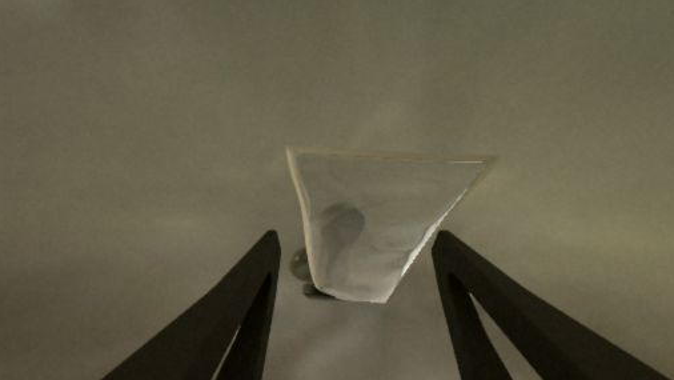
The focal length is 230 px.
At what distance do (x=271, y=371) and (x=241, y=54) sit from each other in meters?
0.24

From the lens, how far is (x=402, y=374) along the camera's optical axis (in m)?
0.16

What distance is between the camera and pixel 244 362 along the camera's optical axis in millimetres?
71

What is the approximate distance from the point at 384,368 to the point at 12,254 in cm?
19.9

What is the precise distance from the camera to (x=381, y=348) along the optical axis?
169 mm

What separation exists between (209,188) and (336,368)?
18.2 centimetres

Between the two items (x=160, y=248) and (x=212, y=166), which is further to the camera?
(x=160, y=248)

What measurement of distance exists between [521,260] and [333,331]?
14.7 cm

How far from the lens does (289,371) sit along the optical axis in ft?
0.63

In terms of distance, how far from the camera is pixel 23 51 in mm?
30

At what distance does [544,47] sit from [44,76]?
0.237ft

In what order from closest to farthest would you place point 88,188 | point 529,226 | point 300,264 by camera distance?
point 88,188 → point 529,226 → point 300,264

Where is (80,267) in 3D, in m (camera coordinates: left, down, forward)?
(0.112, 0.034, 0.101)

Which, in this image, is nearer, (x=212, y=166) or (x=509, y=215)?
(x=212, y=166)

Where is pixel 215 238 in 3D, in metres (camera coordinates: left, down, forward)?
(0.058, 0.022, 0.109)

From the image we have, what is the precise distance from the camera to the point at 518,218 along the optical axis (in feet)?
0.28

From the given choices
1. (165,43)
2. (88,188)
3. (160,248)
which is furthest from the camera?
(160,248)

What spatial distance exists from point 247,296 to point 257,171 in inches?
1.37

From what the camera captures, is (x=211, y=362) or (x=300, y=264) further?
(x=300, y=264)

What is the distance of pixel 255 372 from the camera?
7.0 cm

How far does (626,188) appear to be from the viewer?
0.06 m

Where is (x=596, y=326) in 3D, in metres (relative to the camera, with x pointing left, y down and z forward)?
(-0.098, 0.051, 0.088)

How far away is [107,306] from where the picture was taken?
13.5 centimetres
